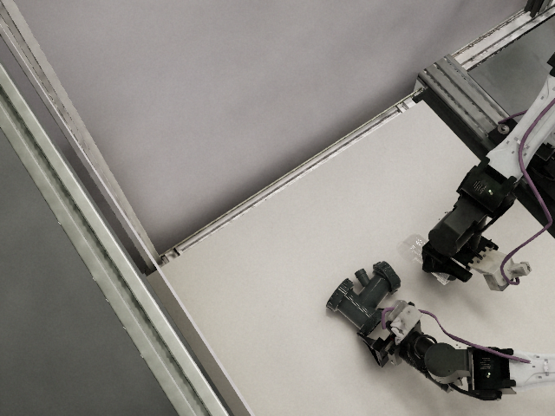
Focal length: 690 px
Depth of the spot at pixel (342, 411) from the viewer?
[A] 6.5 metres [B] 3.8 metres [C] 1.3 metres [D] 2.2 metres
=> C
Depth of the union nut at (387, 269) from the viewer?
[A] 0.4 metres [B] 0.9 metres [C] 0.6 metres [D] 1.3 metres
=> D
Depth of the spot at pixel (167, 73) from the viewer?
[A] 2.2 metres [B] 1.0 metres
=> B
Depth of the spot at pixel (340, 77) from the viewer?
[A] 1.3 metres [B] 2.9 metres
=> A
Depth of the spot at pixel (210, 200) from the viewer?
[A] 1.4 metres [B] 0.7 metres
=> A
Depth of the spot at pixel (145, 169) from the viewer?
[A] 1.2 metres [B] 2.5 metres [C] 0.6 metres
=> A
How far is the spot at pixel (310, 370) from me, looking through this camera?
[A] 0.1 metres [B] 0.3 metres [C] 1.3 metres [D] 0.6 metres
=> C
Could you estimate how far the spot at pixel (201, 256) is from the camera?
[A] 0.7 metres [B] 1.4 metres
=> B
